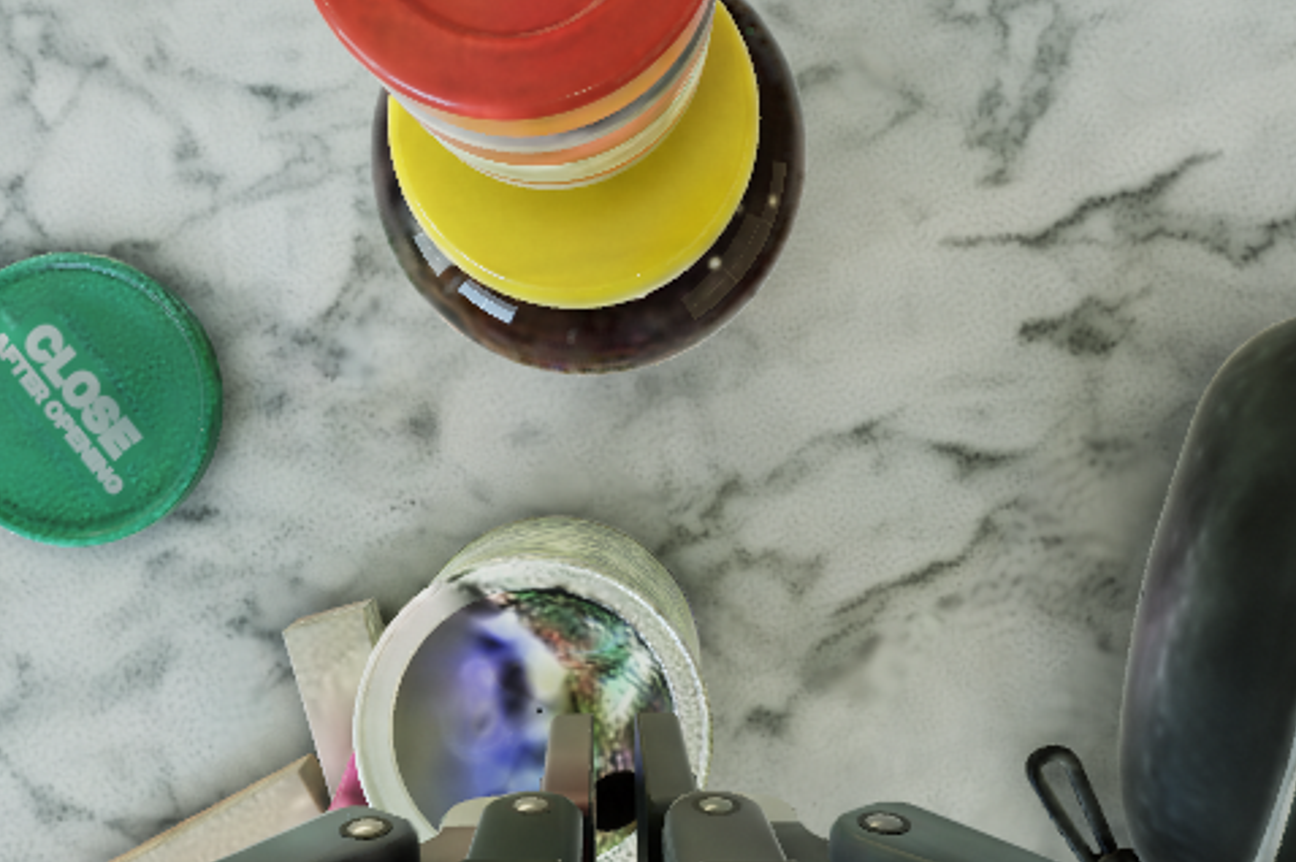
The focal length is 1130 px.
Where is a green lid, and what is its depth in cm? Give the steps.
Location: (36, 399)
Edge pixels: (75, 252), (75, 547)
Apparent size = 547 − 252 = 295 px
Actual size ≈ 8.6 cm
Depth = focal length × actual size / apparent size = 1130 × 8.6 / 295 = 32.9 cm
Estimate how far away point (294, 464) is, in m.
0.334
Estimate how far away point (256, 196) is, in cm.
33.1
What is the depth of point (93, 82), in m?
0.332
